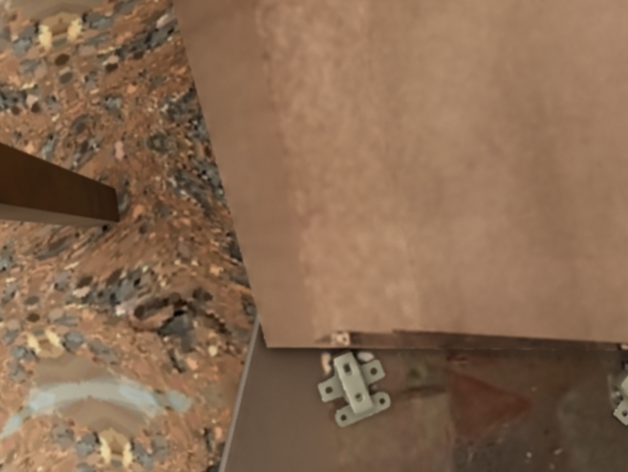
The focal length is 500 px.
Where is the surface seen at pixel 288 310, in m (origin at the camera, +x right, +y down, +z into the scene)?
(-0.023, 0.062, 0.423)

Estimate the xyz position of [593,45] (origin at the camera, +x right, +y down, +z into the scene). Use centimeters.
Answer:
(23.1, -15.9, 43.0)

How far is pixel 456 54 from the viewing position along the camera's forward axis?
0.42m

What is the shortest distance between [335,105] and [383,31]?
0.246ft

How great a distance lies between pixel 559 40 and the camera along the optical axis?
1.404 ft

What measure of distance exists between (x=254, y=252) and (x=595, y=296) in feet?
0.93

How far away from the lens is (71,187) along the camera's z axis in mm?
412

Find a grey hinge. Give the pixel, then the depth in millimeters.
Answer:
(359, 401), 436 millimeters

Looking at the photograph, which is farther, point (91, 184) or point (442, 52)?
point (91, 184)

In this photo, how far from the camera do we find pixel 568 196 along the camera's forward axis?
432 mm

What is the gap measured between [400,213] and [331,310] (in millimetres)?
99

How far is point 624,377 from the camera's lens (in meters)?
0.47

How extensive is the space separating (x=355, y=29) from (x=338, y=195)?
14.1 centimetres

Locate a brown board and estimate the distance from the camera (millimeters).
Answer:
(372, 186), 424 millimeters

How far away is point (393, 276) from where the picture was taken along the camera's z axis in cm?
42.7

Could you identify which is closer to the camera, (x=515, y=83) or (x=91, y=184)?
(x=515, y=83)

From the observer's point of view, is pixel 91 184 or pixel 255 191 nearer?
pixel 255 191

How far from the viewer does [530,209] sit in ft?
1.41

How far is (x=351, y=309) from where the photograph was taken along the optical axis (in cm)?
42.6
